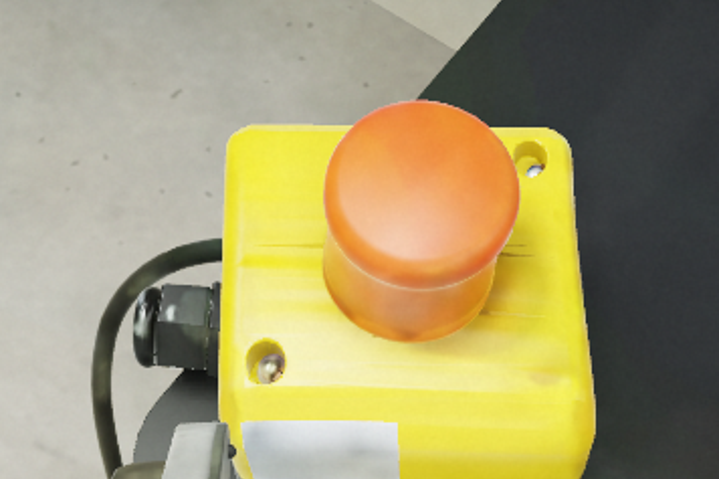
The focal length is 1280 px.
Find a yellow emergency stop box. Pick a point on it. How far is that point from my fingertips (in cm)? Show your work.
Where the fingertips would meet: pixel (508, 473), depth ≈ 16.8 cm
Yellow emergency stop box: pixel (413, 370), depth ≈ 26.1 cm
Ahead = object depth - fingertip depth = 26.1 - 16.8 = 9.3 cm
Right of the fingertips ≈ -0.3 cm
Down from the fingertips ≈ -0.8 cm
Straight-line distance = sqrt(ahead^2 + right^2 + down^2) = sqrt(9.3^2 + (-0.3)^2 + (-0.8)^2) = 9.3 cm
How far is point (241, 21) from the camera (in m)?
1.301
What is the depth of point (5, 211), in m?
1.207
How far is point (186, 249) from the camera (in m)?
0.321
